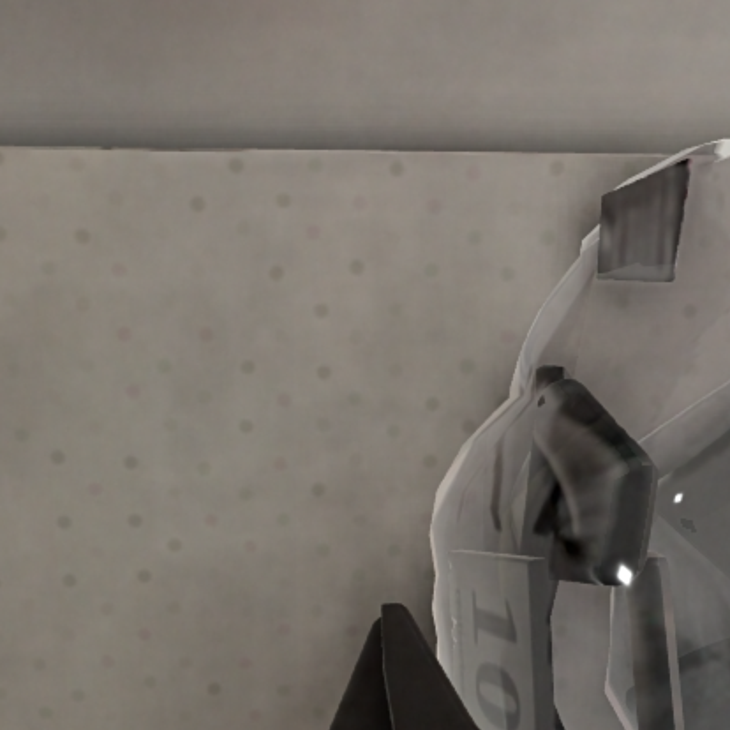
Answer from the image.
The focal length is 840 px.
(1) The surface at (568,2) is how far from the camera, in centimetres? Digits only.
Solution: 15.0
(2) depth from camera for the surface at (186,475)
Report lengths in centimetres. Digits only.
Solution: 14.8
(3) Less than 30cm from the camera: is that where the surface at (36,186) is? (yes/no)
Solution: Yes
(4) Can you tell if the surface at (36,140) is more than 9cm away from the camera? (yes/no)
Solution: Yes
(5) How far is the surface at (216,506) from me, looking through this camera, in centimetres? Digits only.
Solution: 14.9
